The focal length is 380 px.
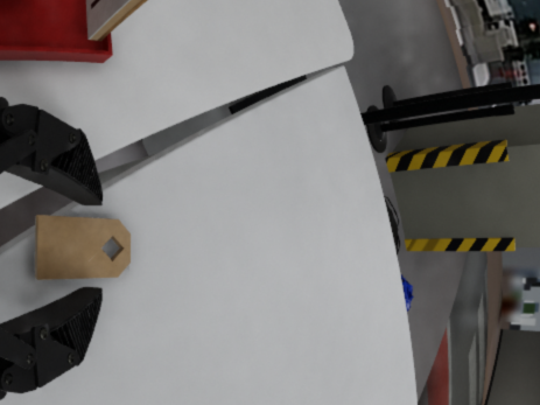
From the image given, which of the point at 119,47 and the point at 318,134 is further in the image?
the point at 318,134

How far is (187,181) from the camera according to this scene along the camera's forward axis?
269 millimetres

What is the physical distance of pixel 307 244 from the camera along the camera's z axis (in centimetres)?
38.4

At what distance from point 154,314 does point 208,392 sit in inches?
3.40

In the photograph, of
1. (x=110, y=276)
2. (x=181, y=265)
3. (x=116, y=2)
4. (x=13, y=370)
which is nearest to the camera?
(x=13, y=370)

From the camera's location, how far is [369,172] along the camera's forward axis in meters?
0.518

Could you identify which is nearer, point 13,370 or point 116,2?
point 13,370

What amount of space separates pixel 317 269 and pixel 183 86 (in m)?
0.233

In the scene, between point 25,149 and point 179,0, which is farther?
point 179,0

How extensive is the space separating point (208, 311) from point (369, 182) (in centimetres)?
32.2

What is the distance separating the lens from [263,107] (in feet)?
1.130

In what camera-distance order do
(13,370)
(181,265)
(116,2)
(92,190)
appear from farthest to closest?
(181,265) → (92,190) → (116,2) → (13,370)

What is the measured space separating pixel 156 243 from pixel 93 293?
72mm

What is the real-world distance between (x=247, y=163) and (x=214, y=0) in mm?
152

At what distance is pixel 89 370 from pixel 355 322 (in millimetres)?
352

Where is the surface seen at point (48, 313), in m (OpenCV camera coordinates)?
(-0.099, 0.050, 0.143)

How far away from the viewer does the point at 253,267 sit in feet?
1.045

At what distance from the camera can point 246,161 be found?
32.1cm

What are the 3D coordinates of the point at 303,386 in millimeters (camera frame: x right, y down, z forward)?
(41, 196, 370)

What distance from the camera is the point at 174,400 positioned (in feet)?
0.797

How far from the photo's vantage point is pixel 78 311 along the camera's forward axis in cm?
15.2

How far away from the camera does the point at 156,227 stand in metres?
0.246

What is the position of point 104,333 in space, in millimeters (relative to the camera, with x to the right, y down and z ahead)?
(-102, 81, 208)
